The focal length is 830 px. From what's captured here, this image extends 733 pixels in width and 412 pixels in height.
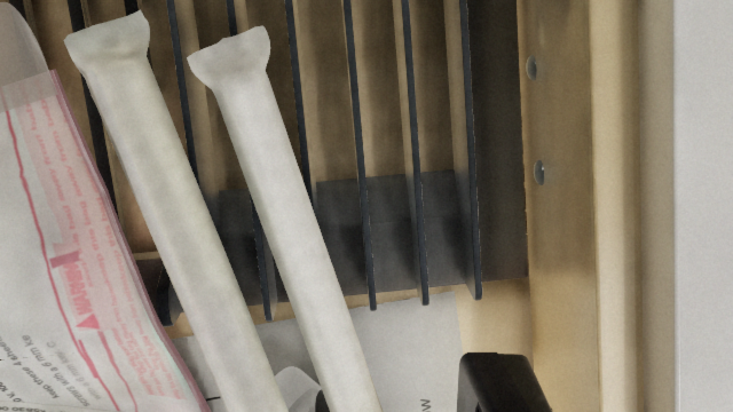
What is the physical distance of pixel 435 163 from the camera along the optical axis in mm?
287

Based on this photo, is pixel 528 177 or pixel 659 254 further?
pixel 528 177

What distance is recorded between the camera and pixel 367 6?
10.80 inches

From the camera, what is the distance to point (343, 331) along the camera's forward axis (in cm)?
25.0

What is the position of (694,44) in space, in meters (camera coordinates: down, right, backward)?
(-0.036, 0.072, -0.183)

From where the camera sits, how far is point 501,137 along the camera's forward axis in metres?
0.275

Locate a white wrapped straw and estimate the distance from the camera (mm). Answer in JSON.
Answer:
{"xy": [197, 244], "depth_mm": 237}

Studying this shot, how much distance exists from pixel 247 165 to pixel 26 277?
7.4 centimetres

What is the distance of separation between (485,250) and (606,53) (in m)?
0.099

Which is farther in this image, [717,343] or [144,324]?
[144,324]

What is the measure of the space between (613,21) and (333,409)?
0.142m

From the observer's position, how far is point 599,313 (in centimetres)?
21.8

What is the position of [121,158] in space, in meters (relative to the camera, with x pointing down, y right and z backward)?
(-0.013, -0.069, -0.233)

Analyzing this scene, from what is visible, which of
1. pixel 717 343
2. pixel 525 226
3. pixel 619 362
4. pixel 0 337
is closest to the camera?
pixel 717 343

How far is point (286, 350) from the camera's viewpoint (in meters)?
0.299

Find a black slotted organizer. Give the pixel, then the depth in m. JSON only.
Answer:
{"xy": [436, 221], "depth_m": 0.281}

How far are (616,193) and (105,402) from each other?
0.181 meters

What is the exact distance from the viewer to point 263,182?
23.8 cm

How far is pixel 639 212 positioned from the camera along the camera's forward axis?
213 mm
